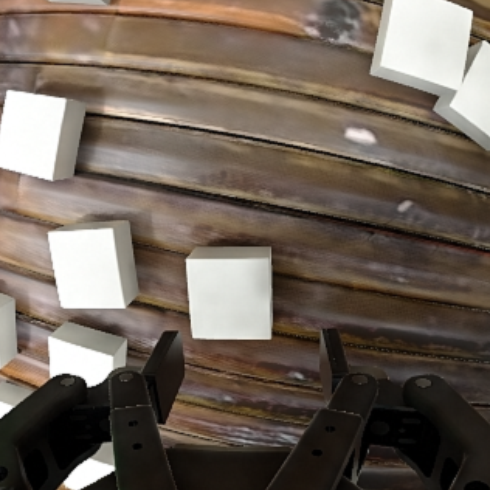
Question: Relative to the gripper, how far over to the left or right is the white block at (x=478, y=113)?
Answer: Right 11.9 centimeters.

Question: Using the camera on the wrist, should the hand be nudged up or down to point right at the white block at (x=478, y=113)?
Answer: Up.

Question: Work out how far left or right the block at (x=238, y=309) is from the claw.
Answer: Left 1.1 centimeters.

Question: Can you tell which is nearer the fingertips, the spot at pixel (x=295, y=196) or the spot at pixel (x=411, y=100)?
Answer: The spot at pixel (x=295, y=196).

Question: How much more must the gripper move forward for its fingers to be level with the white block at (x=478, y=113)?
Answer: About 4.8 centimeters.

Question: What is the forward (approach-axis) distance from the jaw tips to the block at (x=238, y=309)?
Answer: About 5.0 centimeters.

